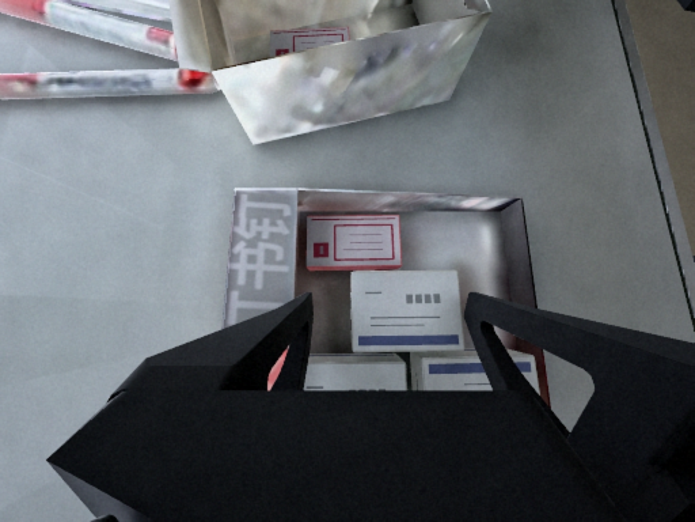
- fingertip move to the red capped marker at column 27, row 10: left: 24 centimetres, up: 15 centimetres, forward: 13 centimetres
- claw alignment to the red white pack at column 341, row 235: left: 2 centimetres, up: 2 centimetres
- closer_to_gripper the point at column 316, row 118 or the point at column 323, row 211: the point at column 323, row 211
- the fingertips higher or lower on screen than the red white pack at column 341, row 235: lower
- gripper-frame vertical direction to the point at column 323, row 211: up
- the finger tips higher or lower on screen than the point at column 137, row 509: higher
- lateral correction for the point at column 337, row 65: left
